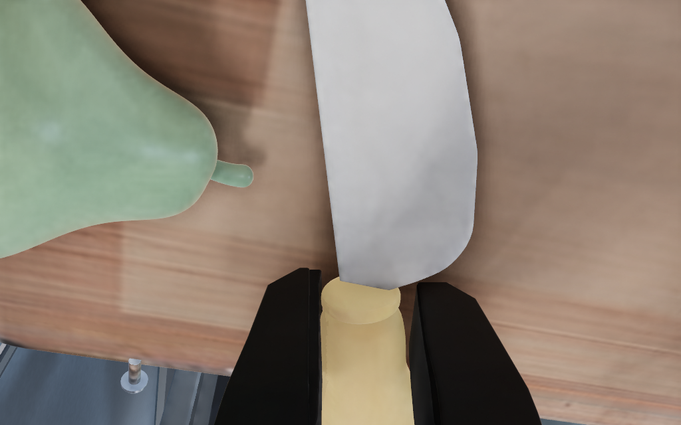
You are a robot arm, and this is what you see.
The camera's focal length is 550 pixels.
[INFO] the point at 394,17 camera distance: 3 inches
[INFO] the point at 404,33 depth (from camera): 3 inches
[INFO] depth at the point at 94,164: 3 inches
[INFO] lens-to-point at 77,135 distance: 3 inches
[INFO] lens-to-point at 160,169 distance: 3 inches
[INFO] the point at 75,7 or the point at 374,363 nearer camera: the point at 75,7
